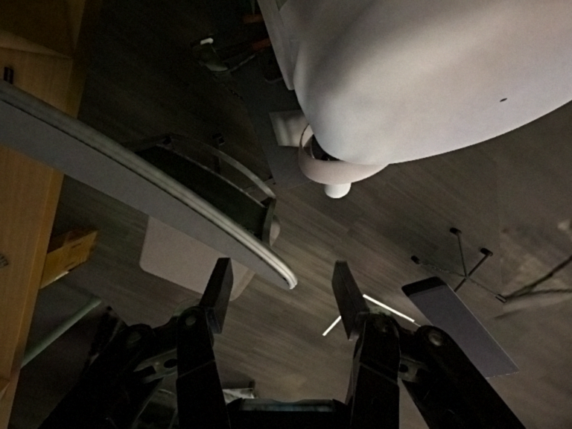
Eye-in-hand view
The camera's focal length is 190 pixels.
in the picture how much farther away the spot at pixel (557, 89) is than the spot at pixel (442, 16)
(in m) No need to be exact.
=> 0.03 metres.
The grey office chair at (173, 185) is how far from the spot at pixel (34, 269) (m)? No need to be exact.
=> 0.76 metres.
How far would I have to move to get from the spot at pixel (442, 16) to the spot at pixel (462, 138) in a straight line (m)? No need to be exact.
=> 0.08 metres.
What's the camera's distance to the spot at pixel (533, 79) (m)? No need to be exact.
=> 0.08 metres.
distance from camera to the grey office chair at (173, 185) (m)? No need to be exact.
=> 0.14 metres.
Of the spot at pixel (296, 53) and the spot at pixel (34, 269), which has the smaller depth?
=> The spot at pixel (296, 53).
